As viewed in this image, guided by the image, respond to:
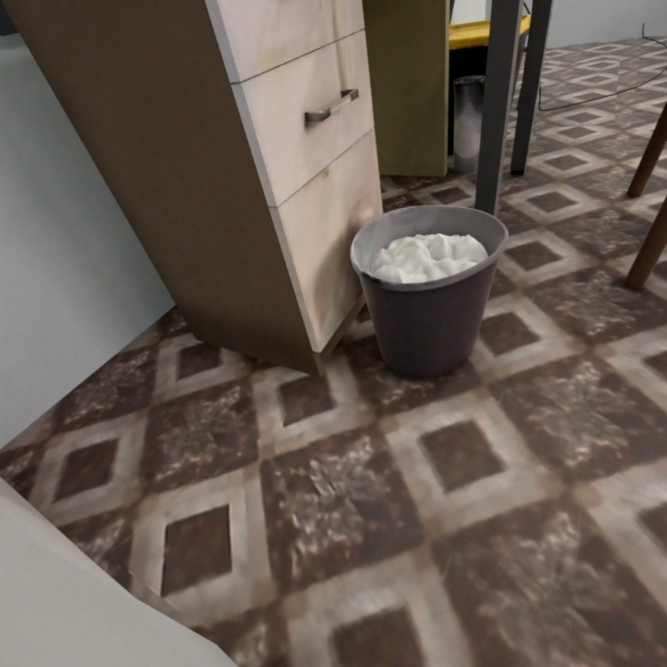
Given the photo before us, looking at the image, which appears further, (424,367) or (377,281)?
(424,367)

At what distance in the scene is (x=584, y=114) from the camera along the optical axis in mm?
1466

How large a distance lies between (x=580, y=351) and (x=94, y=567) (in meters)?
0.796

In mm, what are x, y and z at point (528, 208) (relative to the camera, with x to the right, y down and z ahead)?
(525, -337, 1034)

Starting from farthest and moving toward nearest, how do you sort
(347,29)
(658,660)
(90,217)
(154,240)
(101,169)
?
1. (90,217)
2. (154,240)
3. (101,169)
4. (347,29)
5. (658,660)

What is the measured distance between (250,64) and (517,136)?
0.994 m

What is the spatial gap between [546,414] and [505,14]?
63.7cm

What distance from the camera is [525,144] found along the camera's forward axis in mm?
1121

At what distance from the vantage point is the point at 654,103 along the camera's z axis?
4.679ft

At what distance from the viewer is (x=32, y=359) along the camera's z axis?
2.406 ft

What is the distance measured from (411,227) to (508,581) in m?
0.535

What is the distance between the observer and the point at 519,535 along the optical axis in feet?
1.545

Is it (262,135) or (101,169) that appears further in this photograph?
(101,169)

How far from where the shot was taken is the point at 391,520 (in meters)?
0.510

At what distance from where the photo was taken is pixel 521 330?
2.350ft

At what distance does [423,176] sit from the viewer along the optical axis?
1.301 metres

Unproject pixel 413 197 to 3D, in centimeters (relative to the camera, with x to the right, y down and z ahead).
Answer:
(24.9, -42.3, 119.8)
